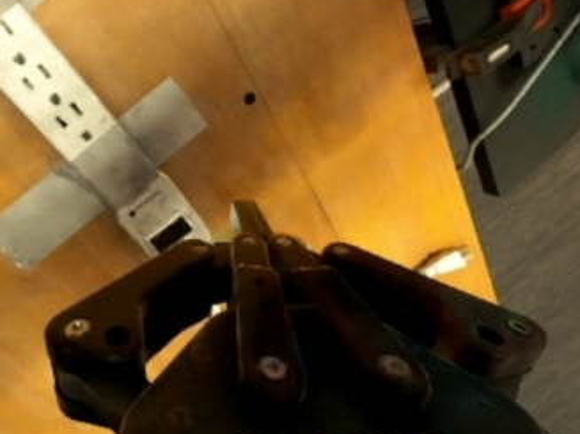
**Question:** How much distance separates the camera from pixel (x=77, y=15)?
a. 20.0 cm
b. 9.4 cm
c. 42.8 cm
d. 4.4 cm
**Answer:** a

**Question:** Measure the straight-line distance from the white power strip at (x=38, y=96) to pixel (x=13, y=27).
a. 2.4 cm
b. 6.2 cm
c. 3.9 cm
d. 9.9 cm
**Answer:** c

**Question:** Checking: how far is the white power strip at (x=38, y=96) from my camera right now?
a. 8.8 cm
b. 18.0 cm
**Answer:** b

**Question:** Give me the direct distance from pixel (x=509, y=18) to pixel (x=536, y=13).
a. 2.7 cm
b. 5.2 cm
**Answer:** a

